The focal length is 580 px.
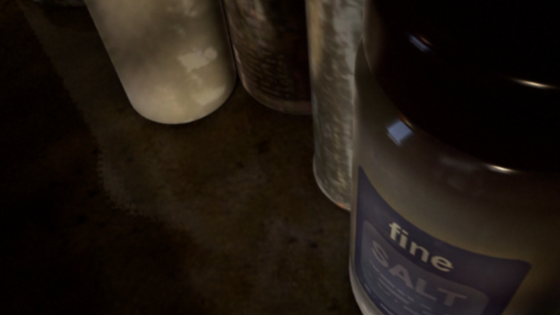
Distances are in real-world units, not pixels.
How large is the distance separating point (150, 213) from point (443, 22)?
0.122 meters

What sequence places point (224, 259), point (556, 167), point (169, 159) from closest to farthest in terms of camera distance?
1. point (556, 167)
2. point (224, 259)
3. point (169, 159)

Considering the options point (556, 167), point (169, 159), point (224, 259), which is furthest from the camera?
point (169, 159)

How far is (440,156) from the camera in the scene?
77mm

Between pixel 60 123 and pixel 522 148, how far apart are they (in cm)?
16.2

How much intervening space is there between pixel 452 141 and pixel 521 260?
26 millimetres

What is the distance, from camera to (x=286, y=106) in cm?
18.1

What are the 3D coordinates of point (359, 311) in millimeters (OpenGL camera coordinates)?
(20, -39, -147)

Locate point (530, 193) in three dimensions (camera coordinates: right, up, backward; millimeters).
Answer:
(32, -5, -74)

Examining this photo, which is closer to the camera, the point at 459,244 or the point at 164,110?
the point at 459,244

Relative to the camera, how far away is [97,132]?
0.189m

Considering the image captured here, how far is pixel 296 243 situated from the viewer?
16.0 centimetres

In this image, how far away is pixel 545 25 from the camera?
0.210 ft

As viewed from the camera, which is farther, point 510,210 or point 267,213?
point 267,213

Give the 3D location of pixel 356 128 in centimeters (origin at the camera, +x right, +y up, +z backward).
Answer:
(1.3, 0.5, -9.6)

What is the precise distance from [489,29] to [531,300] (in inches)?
2.19

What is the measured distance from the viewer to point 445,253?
0.091m

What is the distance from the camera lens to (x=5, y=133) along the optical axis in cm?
19.3

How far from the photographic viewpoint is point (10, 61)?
0.213m

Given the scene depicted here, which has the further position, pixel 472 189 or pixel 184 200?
pixel 184 200

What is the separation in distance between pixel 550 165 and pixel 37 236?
14.5 cm

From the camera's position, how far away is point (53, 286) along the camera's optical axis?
6.23 inches

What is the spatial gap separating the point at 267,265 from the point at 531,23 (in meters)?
0.107
